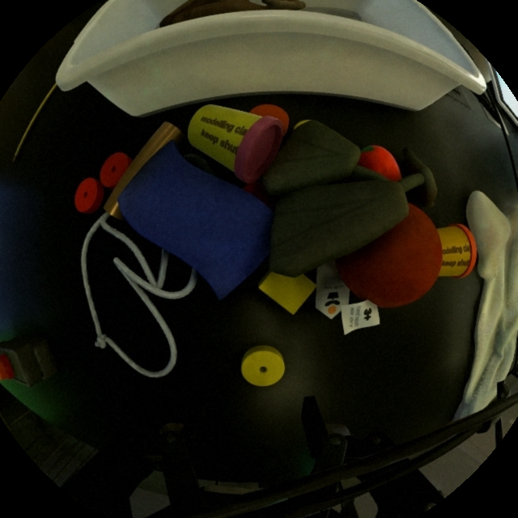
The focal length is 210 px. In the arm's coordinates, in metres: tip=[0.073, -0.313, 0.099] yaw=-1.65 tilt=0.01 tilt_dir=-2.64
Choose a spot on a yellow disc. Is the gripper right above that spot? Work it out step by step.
Yellow disc: at (261, 363)
Where the gripper would land: (256, 381)
Error right in the image ≈ 0.004 m
Error up in the image ≈ 0.017 m
Image right, in the arm's axes = (cos(yaw), sin(yaw)) = (cos(-1.65), sin(-1.65)) = (-0.079, -0.997)
Image up, in the arm's axes = (-sin(yaw), cos(yaw)) = (0.997, -0.079)
Move = error right * image right + error up * image up = 0.004 * (-0.079, -0.997) + 0.017 * (0.997, -0.079) = (0.017, -0.005) m
Target = tip + move = (0.073, -0.313) + (0.017, -0.005) = (0.090, -0.318) m
Distance to move = sqrt(0.017^2 + (-0.005)^2) = 0.018 m
Lined up (within 0.02 m)? 0.018 < 0.02, so yes
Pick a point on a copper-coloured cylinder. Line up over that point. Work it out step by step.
Copper-coloured cylinder: at (158, 142)
Where the gripper would land: (256, 381)
Error right in the image ≈ -0.076 m
Error up in the image ≈ 0.188 m
Image right, in the arm's axes = (cos(yaw), sin(yaw)) = (cos(-1.65), sin(-1.65)) = (-0.079, -0.997)
Image up, in the arm's axes = (-sin(yaw), cos(yaw)) = (0.997, -0.079)
Move = error right * image right + error up * image up = -0.076 * (-0.079, -0.997) + 0.188 * (0.997, -0.079) = (0.193, 0.061) m
Target = tip + move = (0.073, -0.313) + (0.193, 0.061) = (0.266, -0.252) m
Distance to move = sqrt(0.193^2 + 0.061^2) = 0.202 m
Lined up already (within 0.02 m)? 0.202 >= 0.02, so no
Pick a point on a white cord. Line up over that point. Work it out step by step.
White cord: at (142, 261)
Where the gripper would land: (256, 381)
Error right in the image ≈ -0.089 m
Error up in the image ≈ 0.094 m
Image right, in the arm's axes = (cos(yaw), sin(yaw)) = (cos(-1.65), sin(-1.65)) = (-0.079, -0.997)
Image up, in the arm's axes = (-sin(yaw), cos(yaw)) = (0.997, -0.079)
Move = error right * image right + error up * image up = -0.089 * (-0.079, -0.997) + 0.094 * (0.997, -0.079) = (0.101, 0.081) m
Target = tip + move = (0.073, -0.313) + (0.101, 0.081) = (0.174, -0.232) m
Distance to move = sqrt(0.101^2 + 0.081^2) = 0.129 m
Lined up already (within 0.02 m)? 0.129 >= 0.02, so no
